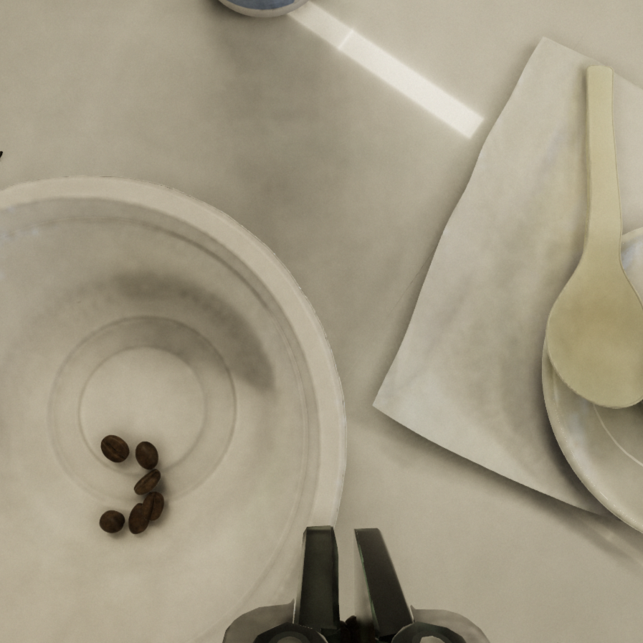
**What three-part shift, in the hand's frame, reaches the pale utensil located at 617,364?**
10.0 centimetres right, then 4.4 centimetres up, then 4.5 centimetres forward

**Which is nearer to the fingertips of the gripper, the coffee bean located at 112,450 or the point at 590,629?**
The coffee bean located at 112,450

**Determine the axial distance between the fingertips and the point at 312,489.**
About 1.6 centimetres

